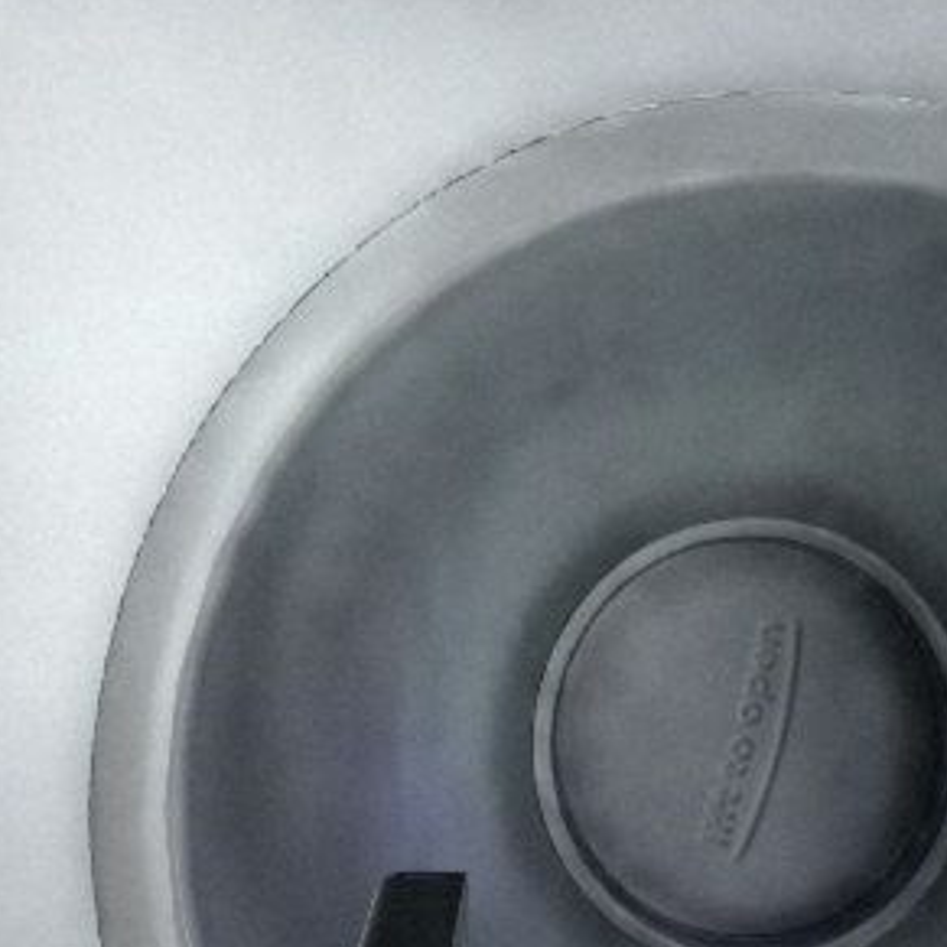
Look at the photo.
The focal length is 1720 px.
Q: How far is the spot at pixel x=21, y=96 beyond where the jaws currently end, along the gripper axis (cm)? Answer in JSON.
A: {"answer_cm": 5.6}
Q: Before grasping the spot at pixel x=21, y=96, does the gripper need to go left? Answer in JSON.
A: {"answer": true}
